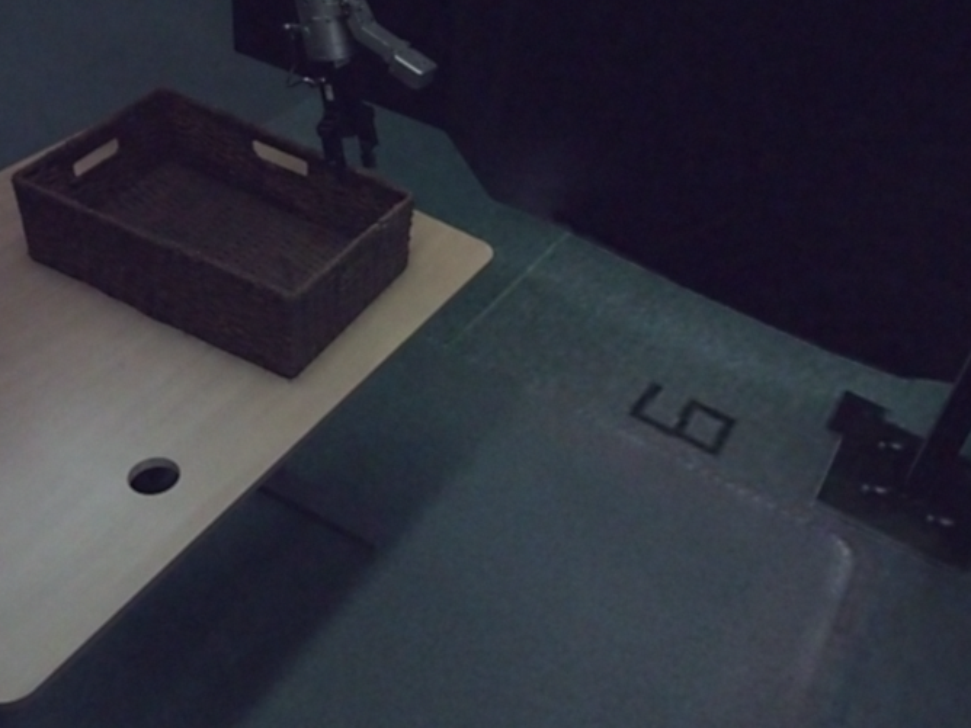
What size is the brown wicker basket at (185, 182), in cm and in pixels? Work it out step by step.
Physical size: about 41.5 cm
Edge pixels: (51, 151), (377, 297)
Apparent size = sqrt((377 - 51)^2 + (297 - 151)^2) = 357 px
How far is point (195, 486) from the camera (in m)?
1.09
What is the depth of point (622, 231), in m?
2.46
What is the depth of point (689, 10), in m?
2.10
